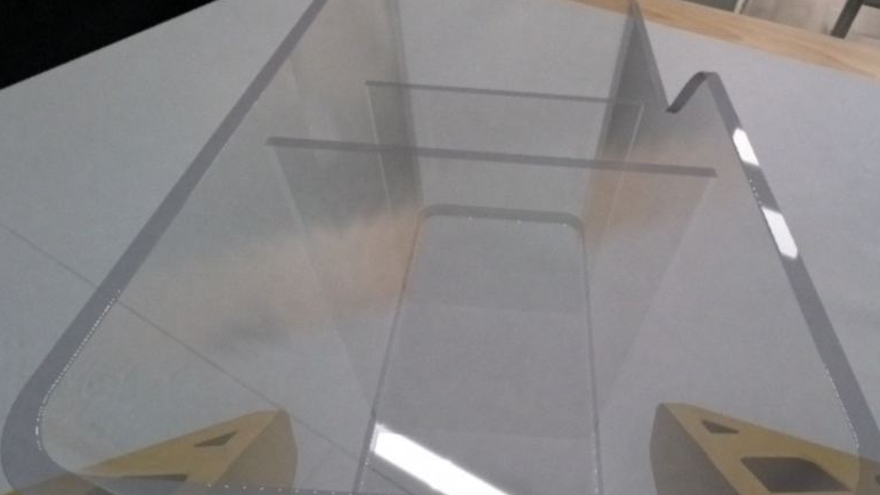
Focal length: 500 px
Q: Closer to the jaws, the spot at (x=63, y=129) or is it the spot at (x=878, y=343)?
A: The spot at (x=878, y=343)
Q: Quick one: lateral offset from the jaws to the spot at (x=878, y=337) (mm)?
A: 129 millimetres to the right
Q: How far in the gripper's pointing direction does the spot at (x=878, y=337) lie beyond the fingertips (mm)?
A: 56 millimetres
